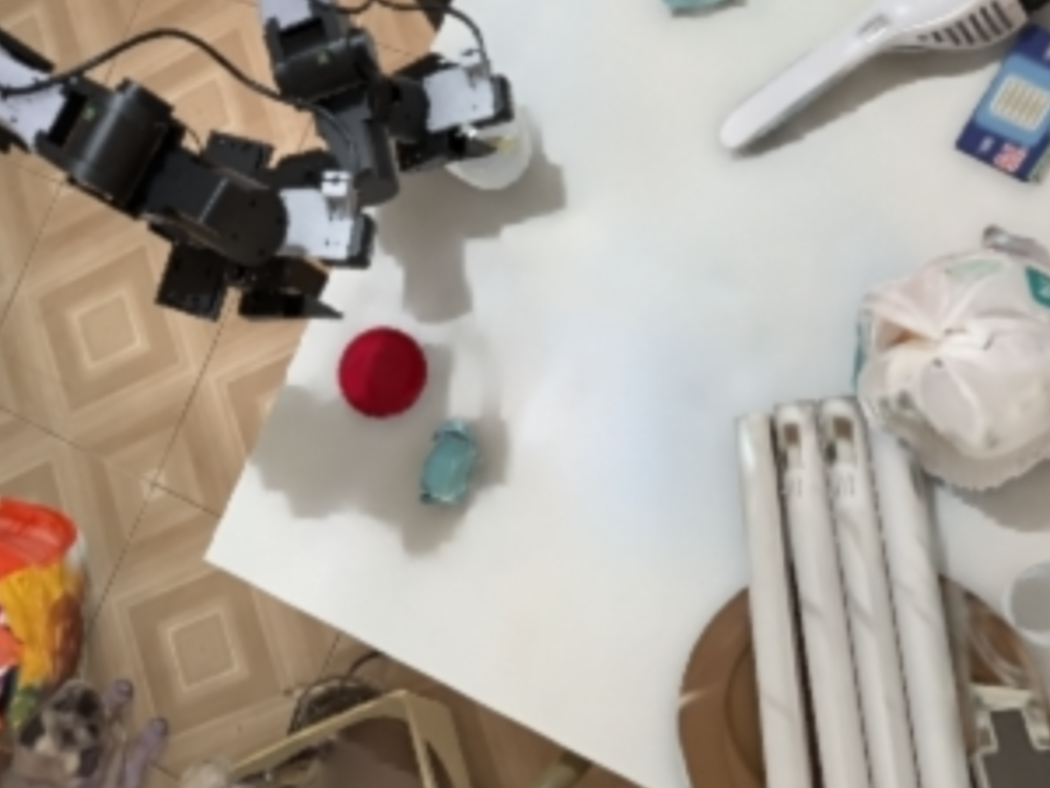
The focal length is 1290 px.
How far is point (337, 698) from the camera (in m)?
2.124
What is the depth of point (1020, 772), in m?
1.086
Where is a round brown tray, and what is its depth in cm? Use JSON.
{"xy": [719, 684], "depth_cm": 119.7}
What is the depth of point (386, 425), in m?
1.365
